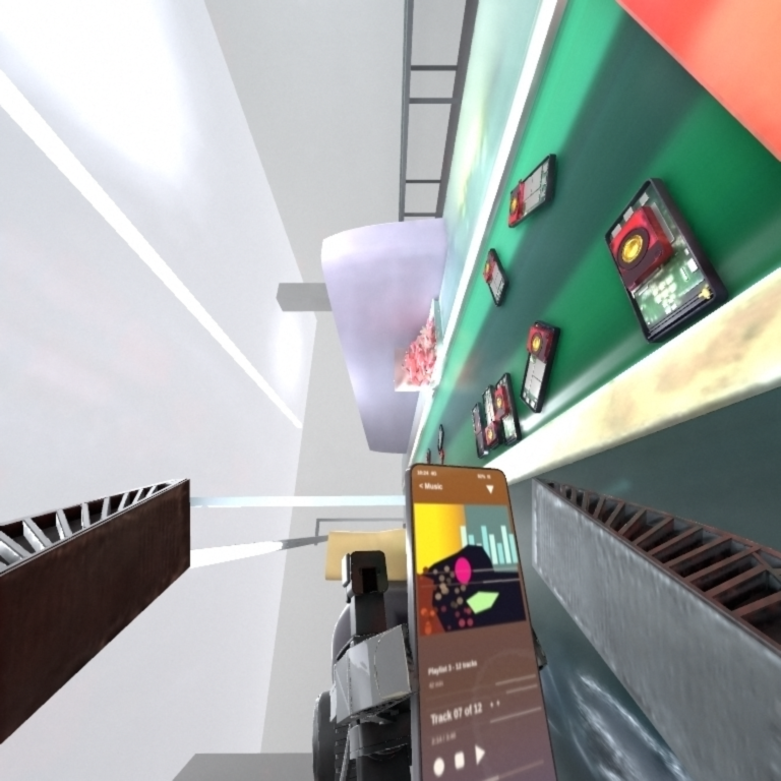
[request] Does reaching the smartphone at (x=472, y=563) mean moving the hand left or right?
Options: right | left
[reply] right
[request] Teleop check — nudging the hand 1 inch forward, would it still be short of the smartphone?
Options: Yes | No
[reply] Yes
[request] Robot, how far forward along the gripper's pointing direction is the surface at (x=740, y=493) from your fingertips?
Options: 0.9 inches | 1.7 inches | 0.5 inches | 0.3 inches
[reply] 1.7 inches
